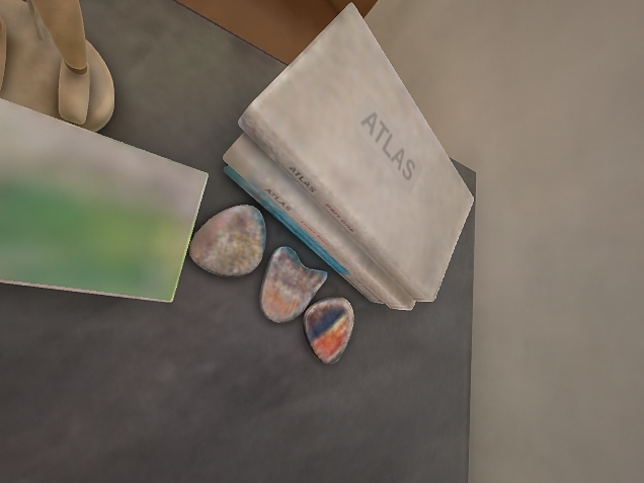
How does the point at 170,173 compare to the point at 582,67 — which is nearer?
the point at 170,173

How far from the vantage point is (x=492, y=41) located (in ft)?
1.67

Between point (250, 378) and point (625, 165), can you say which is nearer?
point (250, 378)

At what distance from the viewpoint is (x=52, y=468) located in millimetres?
178

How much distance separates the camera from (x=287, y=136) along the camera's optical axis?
0.650 feet

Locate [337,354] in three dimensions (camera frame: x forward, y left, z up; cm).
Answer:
(28.9, -1.8, -11.9)

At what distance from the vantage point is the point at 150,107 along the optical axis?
229 millimetres

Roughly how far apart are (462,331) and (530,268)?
137mm

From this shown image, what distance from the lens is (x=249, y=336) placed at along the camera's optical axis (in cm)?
24.9

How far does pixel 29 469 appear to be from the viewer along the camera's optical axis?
0.570 feet

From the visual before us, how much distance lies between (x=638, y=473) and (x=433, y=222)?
0.36 meters

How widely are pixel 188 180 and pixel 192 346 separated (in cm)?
13.1

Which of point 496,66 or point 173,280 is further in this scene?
point 496,66

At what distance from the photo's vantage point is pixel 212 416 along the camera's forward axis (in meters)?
0.23

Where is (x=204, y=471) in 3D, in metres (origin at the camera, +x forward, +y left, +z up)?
(0.220, 0.091, -0.180)

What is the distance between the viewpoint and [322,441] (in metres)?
0.28

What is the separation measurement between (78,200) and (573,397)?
1.687ft
